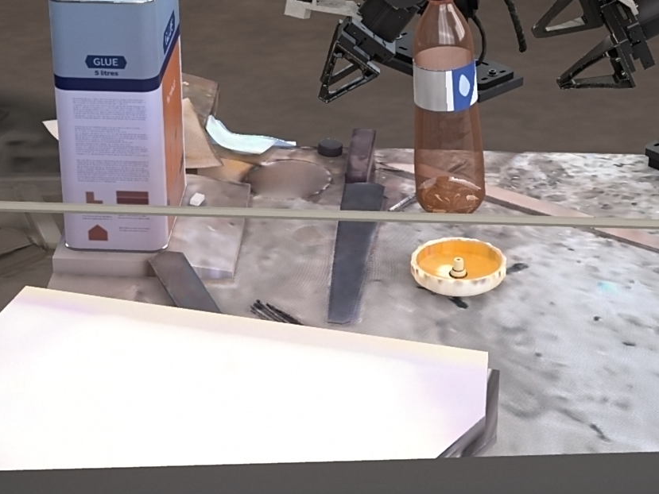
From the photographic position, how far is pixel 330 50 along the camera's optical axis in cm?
235.9

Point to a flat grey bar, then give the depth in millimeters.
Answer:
(177,275), 2065 millimeters

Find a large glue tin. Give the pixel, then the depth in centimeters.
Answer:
(137, 5), 197.7 centimeters

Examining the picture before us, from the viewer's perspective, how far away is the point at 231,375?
155.5 cm

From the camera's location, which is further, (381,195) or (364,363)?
(381,195)

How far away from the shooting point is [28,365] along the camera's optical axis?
1570 mm

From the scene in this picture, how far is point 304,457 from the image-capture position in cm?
145.3

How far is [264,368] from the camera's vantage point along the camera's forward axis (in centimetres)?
156.4

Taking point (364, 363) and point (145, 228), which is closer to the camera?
point (364, 363)

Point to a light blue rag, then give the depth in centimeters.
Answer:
(225, 139), 237.9 centimeters

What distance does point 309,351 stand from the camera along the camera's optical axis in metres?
1.587

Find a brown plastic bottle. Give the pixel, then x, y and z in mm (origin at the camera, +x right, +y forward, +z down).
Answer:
[443,108], at (124, 2139, -152)

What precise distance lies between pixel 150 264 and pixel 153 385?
1.799 feet

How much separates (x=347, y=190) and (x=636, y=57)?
407mm

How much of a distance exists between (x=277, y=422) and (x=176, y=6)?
0.764 meters

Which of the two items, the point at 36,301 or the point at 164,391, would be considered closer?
the point at 164,391

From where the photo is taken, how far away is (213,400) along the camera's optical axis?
1.522 m

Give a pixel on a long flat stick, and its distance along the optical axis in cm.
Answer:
(654,241), 216.1 cm

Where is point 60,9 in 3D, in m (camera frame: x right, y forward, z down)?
(-0.273, 1.985, -0.242)

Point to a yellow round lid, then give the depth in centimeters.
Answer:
(482,270), 210.2 centimeters

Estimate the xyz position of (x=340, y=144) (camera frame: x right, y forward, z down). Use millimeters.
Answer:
(13, 2369, -124)

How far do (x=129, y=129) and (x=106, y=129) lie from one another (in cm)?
2.5

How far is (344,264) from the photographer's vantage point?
211.4cm
